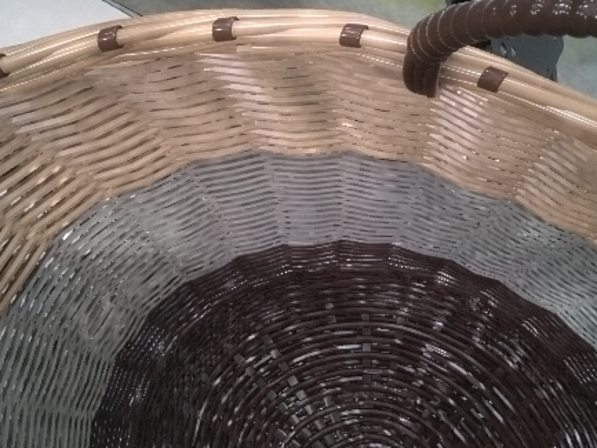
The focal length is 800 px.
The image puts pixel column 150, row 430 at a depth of 21.0 in.
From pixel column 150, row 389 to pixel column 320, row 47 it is 12.8 in.
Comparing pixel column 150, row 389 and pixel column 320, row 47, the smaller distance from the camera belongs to pixel column 320, row 47.
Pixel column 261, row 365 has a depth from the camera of 21.3 in.
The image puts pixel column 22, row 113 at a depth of 11.5 in.
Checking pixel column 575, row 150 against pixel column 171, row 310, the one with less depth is pixel column 575, row 150.
